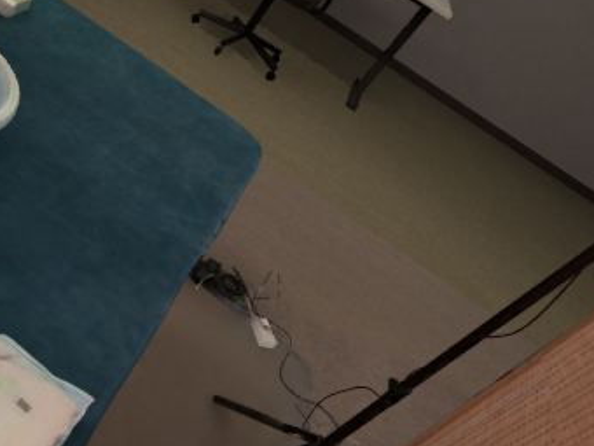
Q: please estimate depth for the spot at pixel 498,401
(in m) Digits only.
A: 1.510
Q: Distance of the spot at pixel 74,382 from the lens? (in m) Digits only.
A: 0.531
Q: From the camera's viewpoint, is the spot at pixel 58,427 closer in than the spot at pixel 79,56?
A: Yep
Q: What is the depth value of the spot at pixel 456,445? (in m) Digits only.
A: 1.494
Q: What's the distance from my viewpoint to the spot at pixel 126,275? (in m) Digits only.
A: 0.685
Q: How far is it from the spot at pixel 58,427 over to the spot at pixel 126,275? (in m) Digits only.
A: 0.275
